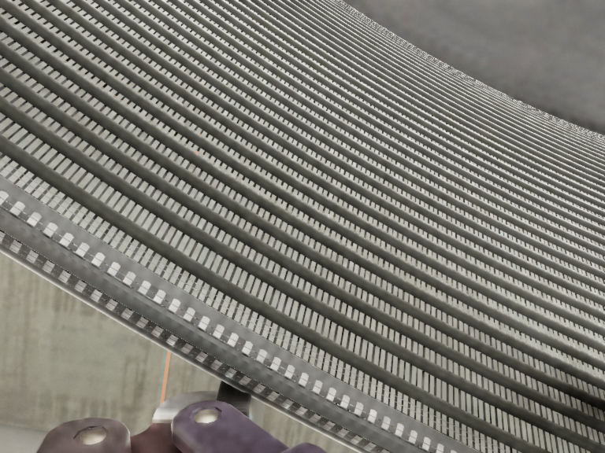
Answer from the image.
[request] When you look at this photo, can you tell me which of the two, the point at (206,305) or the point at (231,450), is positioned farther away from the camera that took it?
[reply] Seen from the camera, of the point at (206,305) and the point at (231,450) the further one is the point at (206,305).
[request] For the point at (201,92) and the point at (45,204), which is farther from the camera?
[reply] Between the point at (201,92) and the point at (45,204), the object deeper in the scene is the point at (201,92).
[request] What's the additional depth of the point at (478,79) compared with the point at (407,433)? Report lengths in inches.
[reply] Relative to the point at (407,433), the point at (478,79) is further back by 16.8 inches.
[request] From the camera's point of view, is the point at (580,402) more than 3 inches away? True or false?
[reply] True
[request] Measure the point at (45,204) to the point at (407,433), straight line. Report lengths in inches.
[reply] Between the point at (45,204) and the point at (407,433), the distance is 3.3 inches.
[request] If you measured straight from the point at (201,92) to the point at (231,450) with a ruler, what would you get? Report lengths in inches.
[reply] The distance from the point at (201,92) to the point at (231,450) is 4.0 inches.
